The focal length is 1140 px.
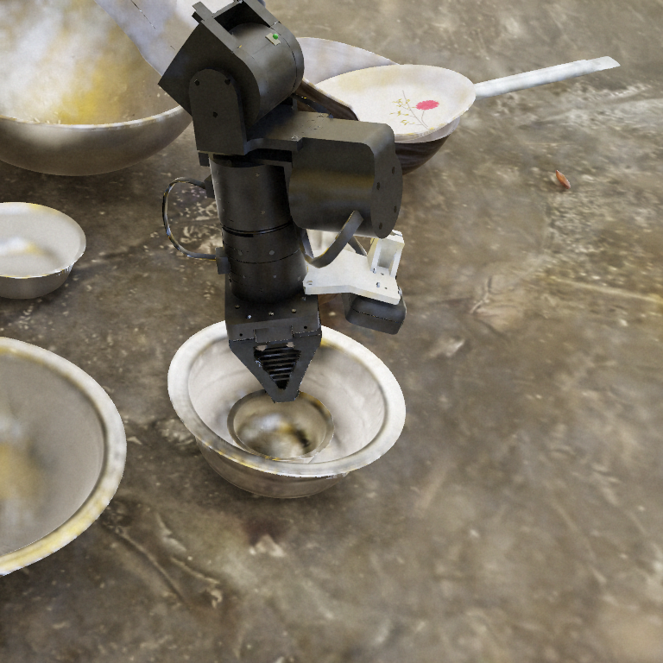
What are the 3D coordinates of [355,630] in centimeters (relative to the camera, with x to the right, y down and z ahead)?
(1.6, 19.8, 75.2)

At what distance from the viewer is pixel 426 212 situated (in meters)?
1.192

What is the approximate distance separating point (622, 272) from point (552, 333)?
0.157 meters

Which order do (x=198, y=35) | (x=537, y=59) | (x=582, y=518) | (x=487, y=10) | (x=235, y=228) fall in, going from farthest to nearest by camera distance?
(x=487, y=10) > (x=537, y=59) > (x=582, y=518) > (x=235, y=228) > (x=198, y=35)

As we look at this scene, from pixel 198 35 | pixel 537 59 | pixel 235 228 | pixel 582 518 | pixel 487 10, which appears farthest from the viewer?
pixel 487 10

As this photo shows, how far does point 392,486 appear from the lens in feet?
2.834

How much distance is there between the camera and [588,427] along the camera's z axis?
3.157ft

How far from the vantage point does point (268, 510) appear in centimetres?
82.1

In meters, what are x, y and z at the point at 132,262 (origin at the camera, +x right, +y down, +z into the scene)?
(-0.180, -0.063, 1.028)

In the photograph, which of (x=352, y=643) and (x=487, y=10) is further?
(x=487, y=10)

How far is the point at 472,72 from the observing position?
1498 millimetres

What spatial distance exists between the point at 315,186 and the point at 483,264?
43.5cm

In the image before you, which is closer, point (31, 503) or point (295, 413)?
point (31, 503)

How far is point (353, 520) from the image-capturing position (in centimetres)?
82.9

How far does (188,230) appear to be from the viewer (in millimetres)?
1085

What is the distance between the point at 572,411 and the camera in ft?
3.202

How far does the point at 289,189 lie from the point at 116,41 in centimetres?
54.8

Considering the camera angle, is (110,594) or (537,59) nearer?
(110,594)

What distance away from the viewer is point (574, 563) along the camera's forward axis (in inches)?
32.92

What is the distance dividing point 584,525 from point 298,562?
23.1 centimetres

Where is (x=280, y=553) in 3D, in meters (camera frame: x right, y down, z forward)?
(-0.036, 0.155, 0.791)

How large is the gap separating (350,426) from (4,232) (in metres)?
0.363

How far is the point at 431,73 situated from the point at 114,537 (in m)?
0.700
